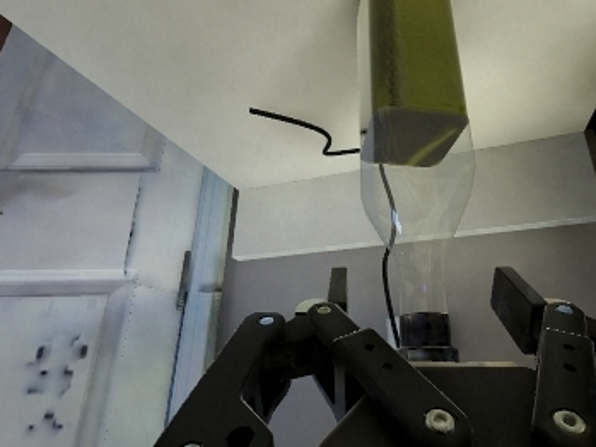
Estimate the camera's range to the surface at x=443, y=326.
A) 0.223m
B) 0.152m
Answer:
B
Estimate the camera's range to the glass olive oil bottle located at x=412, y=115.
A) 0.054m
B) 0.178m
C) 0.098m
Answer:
B
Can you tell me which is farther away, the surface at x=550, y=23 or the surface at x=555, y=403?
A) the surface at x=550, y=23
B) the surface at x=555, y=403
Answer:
A
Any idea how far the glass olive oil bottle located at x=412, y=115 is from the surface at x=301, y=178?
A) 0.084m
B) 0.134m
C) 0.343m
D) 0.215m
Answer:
C
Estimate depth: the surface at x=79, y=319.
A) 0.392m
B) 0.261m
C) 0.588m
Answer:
C
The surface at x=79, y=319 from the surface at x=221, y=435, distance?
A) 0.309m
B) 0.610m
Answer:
B
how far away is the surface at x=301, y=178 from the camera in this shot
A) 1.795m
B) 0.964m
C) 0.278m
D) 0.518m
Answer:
D
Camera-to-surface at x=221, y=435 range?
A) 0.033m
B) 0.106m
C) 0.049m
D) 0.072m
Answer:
D
